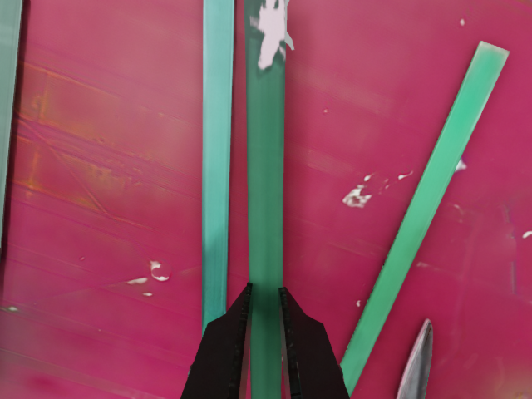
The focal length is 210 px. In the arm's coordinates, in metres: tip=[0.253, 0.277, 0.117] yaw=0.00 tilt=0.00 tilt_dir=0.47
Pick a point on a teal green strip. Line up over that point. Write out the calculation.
Teal green strip: pixel (223, 66)
Spot straight below the gripper: (265, 264)
Offset right in the picture ~ -0.023 m
Offset up in the picture ~ 0.116 m
Picture right, in the arm's axes = (cos(yaw), sin(yaw)) = (cos(0.00), sin(0.00)) = (1.000, 0.000)
Picture up, in the arm's axes = (-sin(yaw), cos(yaw)) = (0.000, 1.000)
Move = offset right * picture right + offset up * picture up = -0.023 * (1.000, 0.000) + 0.116 * (0.000, 1.000) = (-0.023, 0.116) m
Target = tip + move = (0.253, 0.277) + (-0.023, 0.116) = (0.230, 0.393) m
Length of the move = sqrt((-0.023)**2 + 0.116**2) = 0.118 m
Lined up before the move (within 0.02 m)? 0.118 >= 0.02, so no
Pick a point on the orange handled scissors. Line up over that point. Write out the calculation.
Orange handled scissors: pixel (418, 380)
Spot straight below the gripper: (265, 264)
Offset right in the picture ~ 0.103 m
Offset up in the picture ~ -0.081 m
Picture right, in the arm's axes = (cos(yaw), sin(yaw)) = (cos(0.00), sin(0.00)) = (1.000, 0.000)
Picture up, in the arm's axes = (-sin(yaw), cos(yaw)) = (0.000, 1.000)
Move = offset right * picture right + offset up * picture up = 0.103 * (1.000, 0.000) + (-0.081) * (0.000, 1.000) = (0.103, -0.081) m
Target = tip + move = (0.253, 0.277) + (0.103, -0.081) = (0.356, 0.196) m
Length of the move = sqrt(0.103**2 + (-0.081)**2) = 0.131 m
Lined up before the move (within 0.02 m)? 0.131 >= 0.02, so no
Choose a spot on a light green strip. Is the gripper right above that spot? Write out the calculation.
Light green strip: pixel (423, 213)
Spot straight below the gripper: (265, 264)
Offset right in the picture ~ 0.095 m
Offset up in the picture ~ 0.034 m
Picture right, in the arm's axes = (cos(yaw), sin(yaw)) = (cos(0.00), sin(0.00)) = (1.000, 0.000)
Picture up, in the arm's axes = (-sin(yaw), cos(yaw)) = (0.000, 1.000)
Move = offset right * picture right + offset up * picture up = 0.095 * (1.000, 0.000) + 0.034 * (0.000, 1.000) = (0.095, 0.034) m
Target = tip + move = (0.253, 0.277) + (0.095, 0.034) = (0.348, 0.311) m
Length of the move = sqrt(0.095**2 + 0.034**2) = 0.101 m
Lined up (within 0.02 m)? 0.101 >= 0.02, so no
